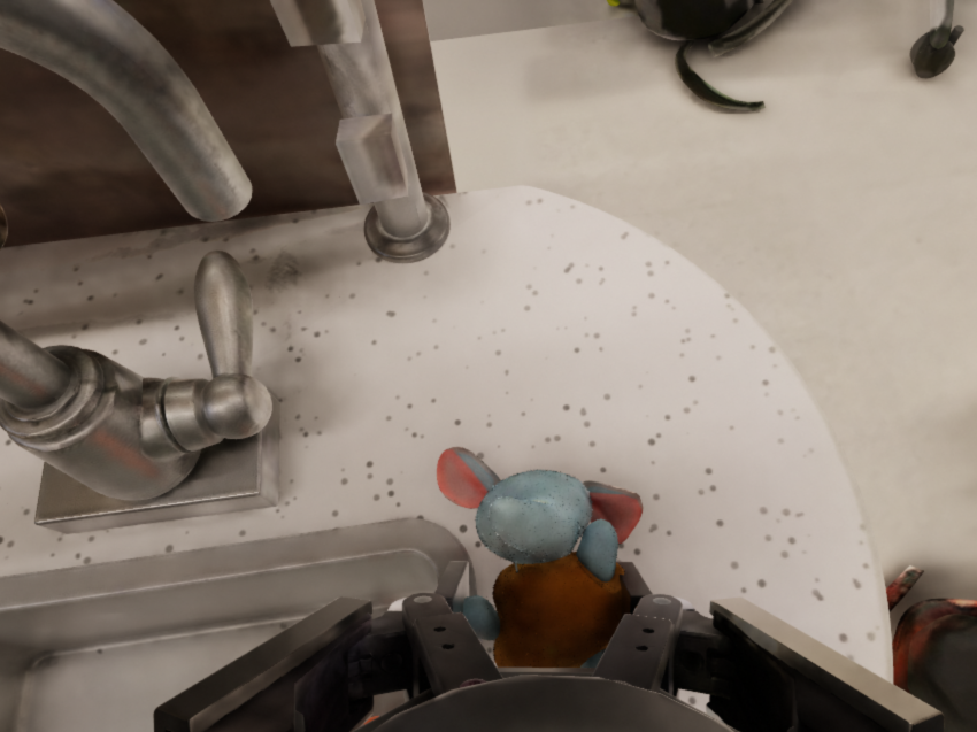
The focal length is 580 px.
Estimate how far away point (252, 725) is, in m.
0.105
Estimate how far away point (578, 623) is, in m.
0.169
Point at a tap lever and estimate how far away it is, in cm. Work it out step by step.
Pixel: (244, 400)
Edge pixels: (194, 280), (224, 437)
Apparent size = √((224 − 194)² + (437 − 280)²) = 160 px
Real size ≈ 6.3 cm
Depth = focal length × real size / apparent size = 580 × 6.3 / 160 = 22.8 cm
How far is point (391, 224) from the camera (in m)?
0.287
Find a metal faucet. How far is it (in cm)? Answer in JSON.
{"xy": [110, 37], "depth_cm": 11.6}
